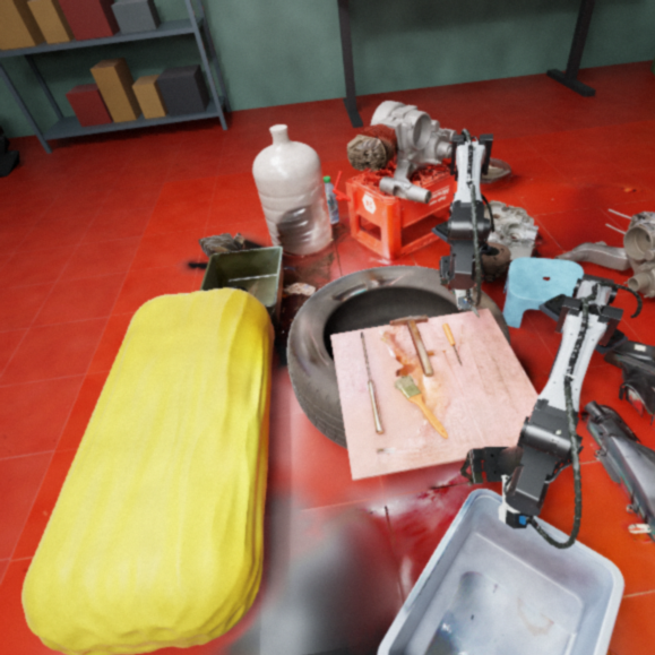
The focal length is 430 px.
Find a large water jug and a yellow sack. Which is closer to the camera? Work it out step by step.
Large water jug: at (278, 189), depth ≈ 158.7 cm
Yellow sack: at (201, 371), depth ≈ 102.1 cm
Comparison: 102.1 < 158.7
Closer to the camera: yellow sack
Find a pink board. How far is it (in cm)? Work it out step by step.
Location: (502, 388)
Edge pixels: (341, 407), (527, 375)
Size in the image = √((527 − 341)² + (407 − 375)²) = 189 px
True size ≈ 43.9 cm
Depth = focal length × true size / size in the image = 430 × 43.9 / 189 = 99.9 cm
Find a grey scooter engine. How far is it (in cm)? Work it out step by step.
Location: (378, 151)
Edge pixels: (379, 188), (426, 112)
Size in the image = √((426 − 379)² + (188 − 112)²) = 89 px
True size ≈ 30.6 cm
Depth = focal length × true size / size in the image = 430 × 30.6 / 89 = 147.8 cm
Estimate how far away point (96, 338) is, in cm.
154.3
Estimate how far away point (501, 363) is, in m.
1.03
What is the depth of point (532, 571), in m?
0.91
